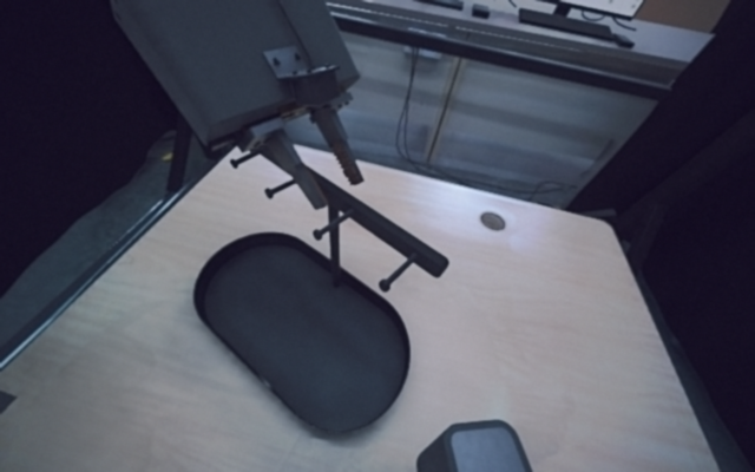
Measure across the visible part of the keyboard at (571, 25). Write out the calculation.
Physical size ≈ 41.2 cm
Edge pixels: (519, 15), (612, 34)
Size in pixels = √((612 - 519)² + (34 - 15)²) = 95 px
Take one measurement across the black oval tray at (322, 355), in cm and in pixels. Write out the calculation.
Physical size ≈ 30.2 cm
Edge pixels: (229, 243), (410, 362)
Size in pixels = √((410 - 229)² + (362 - 243)²) = 217 px
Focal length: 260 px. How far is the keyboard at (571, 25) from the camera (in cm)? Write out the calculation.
Depth = focal length · physical size / size in pixels = 260 · 41.2 / 95 = 112.8 cm
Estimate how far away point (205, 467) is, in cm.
25.4
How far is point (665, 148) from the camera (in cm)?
97.5
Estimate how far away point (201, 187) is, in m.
0.48
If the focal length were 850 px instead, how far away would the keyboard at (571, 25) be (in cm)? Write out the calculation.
Depth = focal length · physical size / size in pixels = 850 · 41.2 / 95 = 368.6 cm
